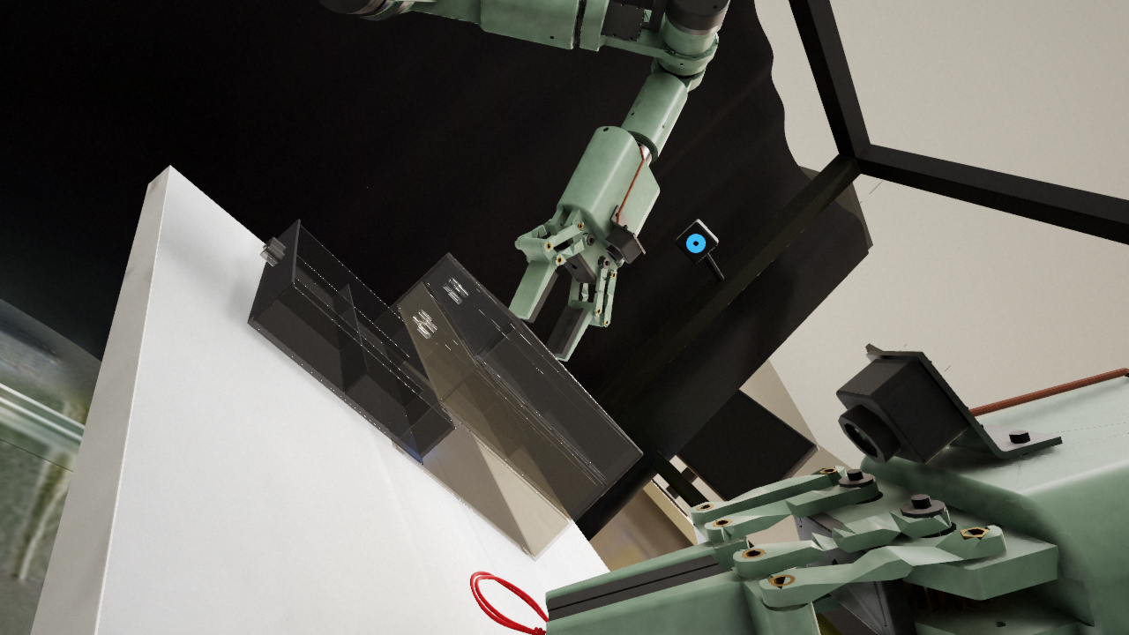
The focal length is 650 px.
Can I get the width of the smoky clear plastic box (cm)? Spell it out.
Eleven centimetres.

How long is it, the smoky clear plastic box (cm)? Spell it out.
Twenty-eight centimetres.

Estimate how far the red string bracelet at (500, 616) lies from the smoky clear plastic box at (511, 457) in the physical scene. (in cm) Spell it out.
Twenty-one centimetres.

